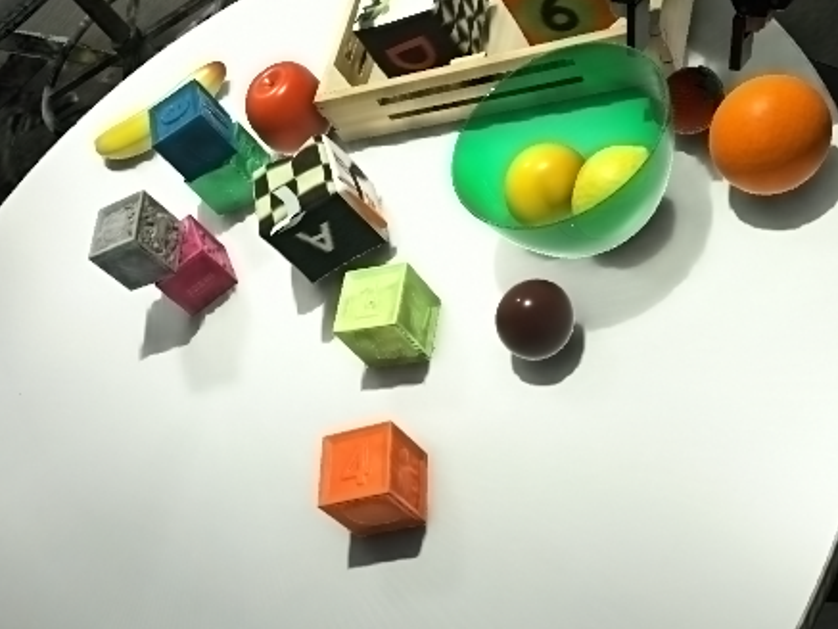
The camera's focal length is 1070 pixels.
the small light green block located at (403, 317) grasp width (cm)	8.0
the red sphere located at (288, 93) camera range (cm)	92.5
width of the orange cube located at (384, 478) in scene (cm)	7.5
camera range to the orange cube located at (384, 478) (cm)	69.0
